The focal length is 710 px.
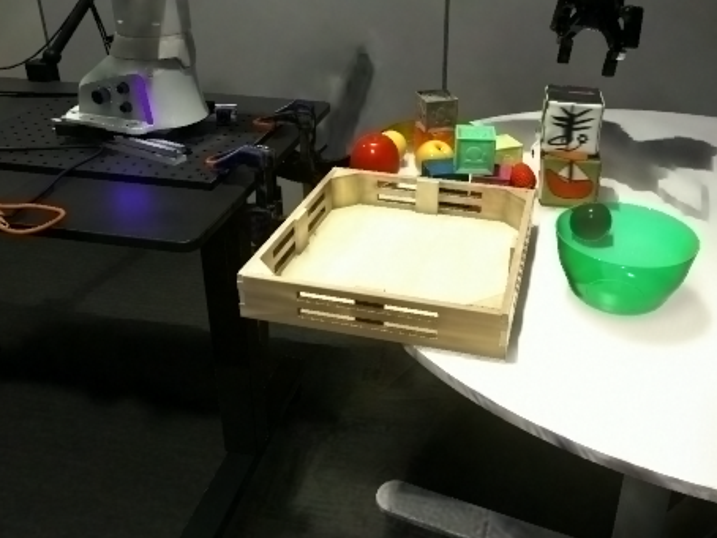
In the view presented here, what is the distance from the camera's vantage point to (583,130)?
92.1 centimetres

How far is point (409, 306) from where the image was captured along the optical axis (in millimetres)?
700

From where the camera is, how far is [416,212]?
0.97 metres

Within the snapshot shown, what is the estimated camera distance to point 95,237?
90.8cm

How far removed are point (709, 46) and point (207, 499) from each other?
160.5 cm

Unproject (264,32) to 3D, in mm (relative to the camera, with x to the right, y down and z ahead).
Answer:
(-272, -689, 2020)

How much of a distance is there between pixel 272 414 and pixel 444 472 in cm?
39.0

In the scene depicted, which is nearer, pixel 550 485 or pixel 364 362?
pixel 550 485

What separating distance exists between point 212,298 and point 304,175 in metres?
0.27

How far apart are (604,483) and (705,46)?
1133 mm

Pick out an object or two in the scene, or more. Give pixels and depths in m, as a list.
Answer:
- green toy block (479, 156): 0.946 m
- patterned block (559, 183): 0.963 m
- green bowl (611, 265): 0.690 m
- grey toy block (428, 106): 1.079 m
- wooden box (444, 291): 0.799 m

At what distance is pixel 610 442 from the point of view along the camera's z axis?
60.0cm

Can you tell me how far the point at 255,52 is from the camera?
205.9 centimetres

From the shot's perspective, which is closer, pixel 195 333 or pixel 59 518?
pixel 59 518

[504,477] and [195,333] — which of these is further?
[195,333]

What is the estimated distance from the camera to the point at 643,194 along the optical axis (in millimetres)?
1021

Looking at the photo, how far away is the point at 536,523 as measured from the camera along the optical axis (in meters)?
1.44

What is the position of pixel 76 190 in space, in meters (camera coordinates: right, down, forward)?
(-0.392, -0.113, 1.017)
